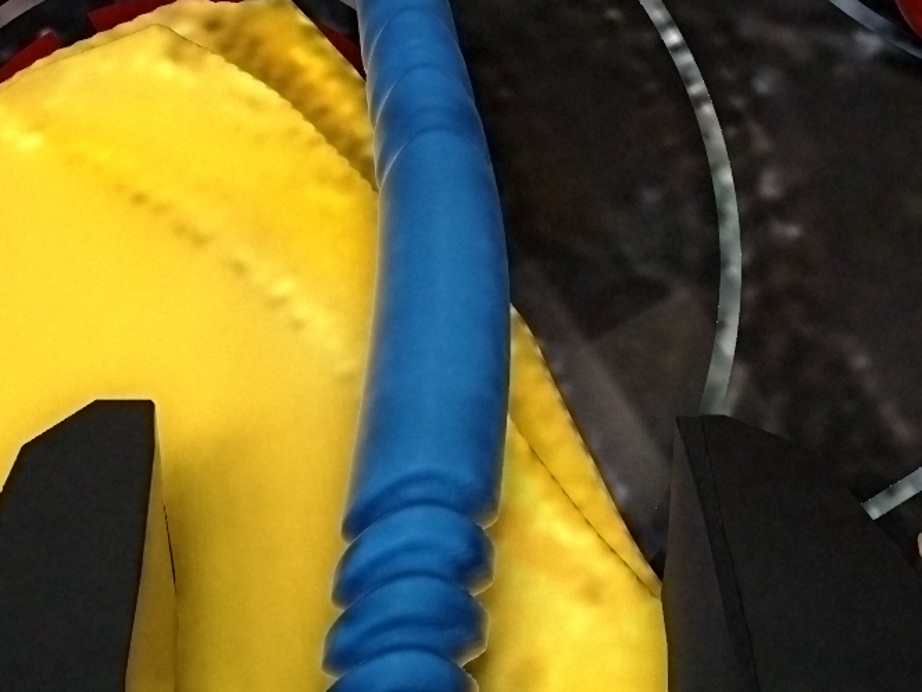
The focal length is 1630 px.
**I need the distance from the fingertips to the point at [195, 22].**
around 5.4 centimeters

